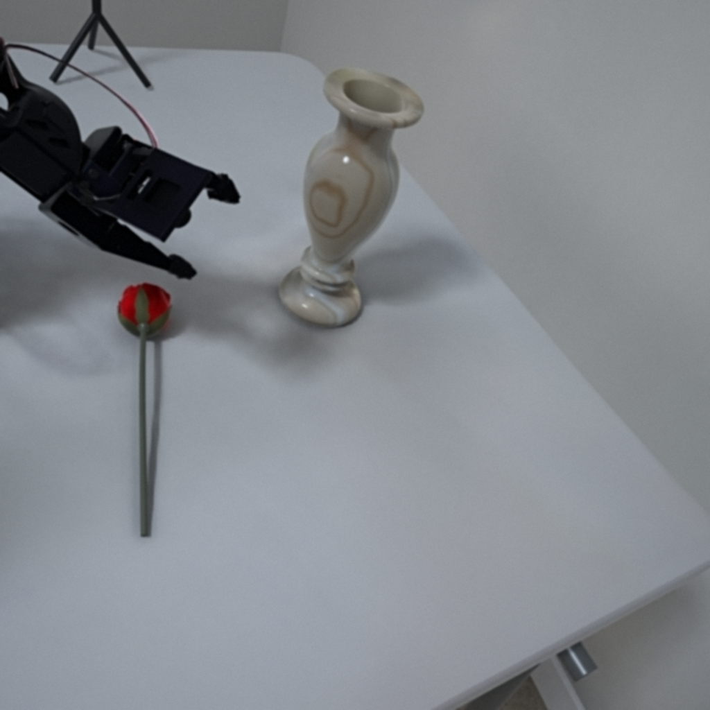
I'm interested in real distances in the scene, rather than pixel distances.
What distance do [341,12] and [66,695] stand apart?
64.69 inches

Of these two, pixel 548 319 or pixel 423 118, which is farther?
pixel 423 118

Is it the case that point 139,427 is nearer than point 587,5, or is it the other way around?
point 139,427

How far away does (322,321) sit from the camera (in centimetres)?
58.0

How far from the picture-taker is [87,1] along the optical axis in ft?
5.686

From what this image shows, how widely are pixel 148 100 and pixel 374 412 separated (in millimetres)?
486

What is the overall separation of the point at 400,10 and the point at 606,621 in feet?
4.271

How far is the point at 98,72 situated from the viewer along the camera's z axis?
0.789 m

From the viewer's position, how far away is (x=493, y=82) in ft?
3.814

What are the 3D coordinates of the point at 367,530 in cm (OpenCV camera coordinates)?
(0.9, 12.1, 46.2)

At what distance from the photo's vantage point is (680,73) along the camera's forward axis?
0.840m

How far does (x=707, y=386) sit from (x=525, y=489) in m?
0.464

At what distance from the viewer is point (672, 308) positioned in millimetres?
890

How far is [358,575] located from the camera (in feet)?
1.437

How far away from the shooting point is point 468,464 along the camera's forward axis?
20.64 inches

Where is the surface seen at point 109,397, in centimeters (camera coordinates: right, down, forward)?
(-17.6, 3.1, 48.4)

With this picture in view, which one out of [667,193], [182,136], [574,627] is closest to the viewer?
[574,627]
